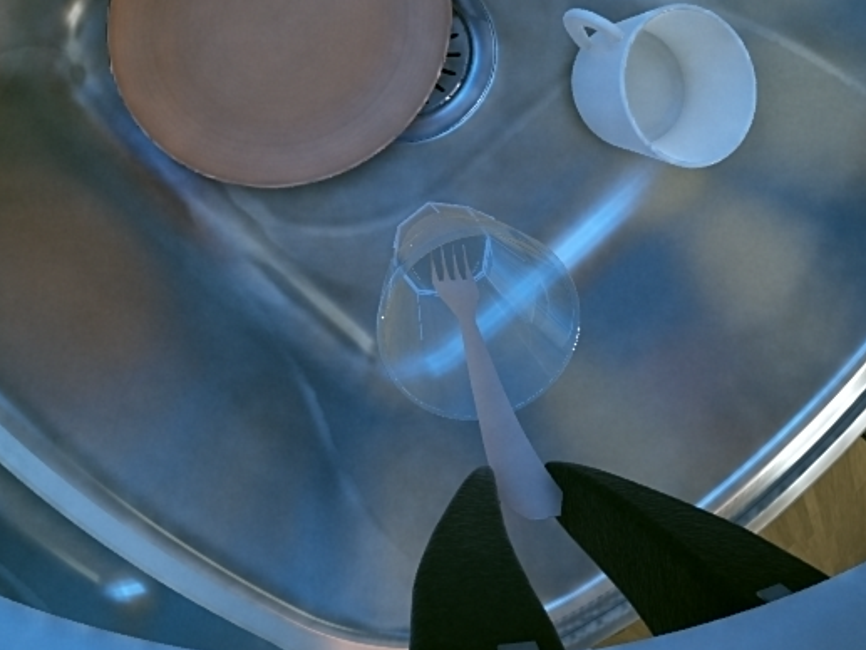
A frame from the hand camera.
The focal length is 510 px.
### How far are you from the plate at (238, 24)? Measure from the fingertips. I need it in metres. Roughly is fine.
0.27

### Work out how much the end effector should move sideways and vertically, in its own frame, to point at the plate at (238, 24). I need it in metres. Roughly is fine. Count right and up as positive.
(-0.13, 0.21)

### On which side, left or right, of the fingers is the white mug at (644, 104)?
right

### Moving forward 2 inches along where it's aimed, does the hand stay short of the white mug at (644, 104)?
yes

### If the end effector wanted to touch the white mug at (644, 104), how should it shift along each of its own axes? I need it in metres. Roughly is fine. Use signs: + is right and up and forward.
(0.12, 0.18, 0.13)

